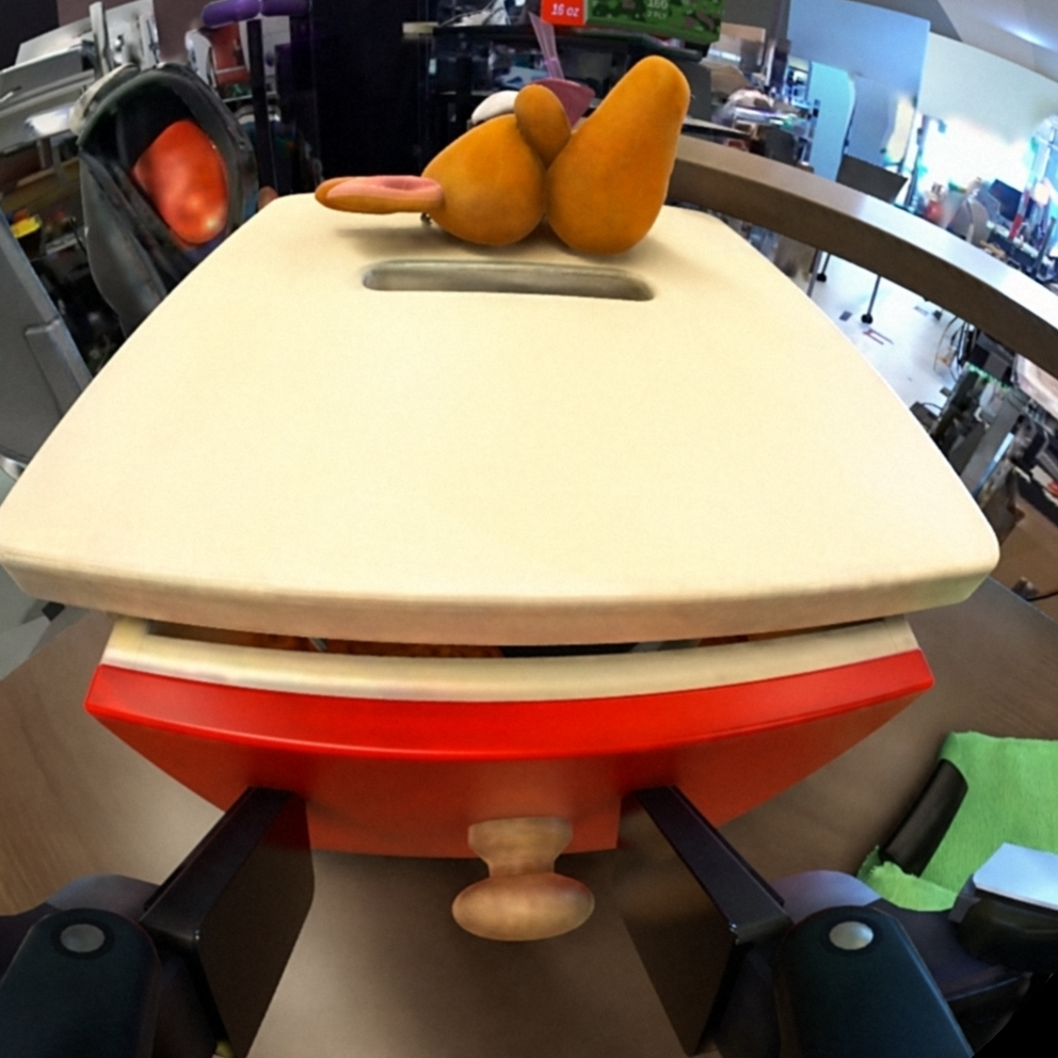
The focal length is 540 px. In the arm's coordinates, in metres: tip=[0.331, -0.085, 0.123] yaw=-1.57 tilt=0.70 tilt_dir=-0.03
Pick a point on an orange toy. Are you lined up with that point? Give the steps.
Orange toy: pixel (501, 167)
Where the gripper would land, going straight down: (456, 876)
Error right in the image ~ 0.006 m
Error up in the image ~ 0.098 m
Image right, in the arm's axes = (cos(yaw), sin(yaw)) = (cos(-1.57), sin(-1.57)) = (0.001, -1.000)
Image up, in the arm's axes = (-sin(yaw), cos(yaw)) = (1.000, 0.001)
Move = error right * image right + error up * image up = 0.006 * (0.001, -1.000) + 0.098 * (1.000, 0.001) = (0.098, -0.006) m
Goal = tip + move = (0.331, -0.085) + (0.098, -0.006) = (0.429, -0.091) m
Length of the move = sqrt(0.098**2 + (-0.006)**2) = 0.098 m
Lined up (within 0.02 m)? 0.098 >= 0.02, so no
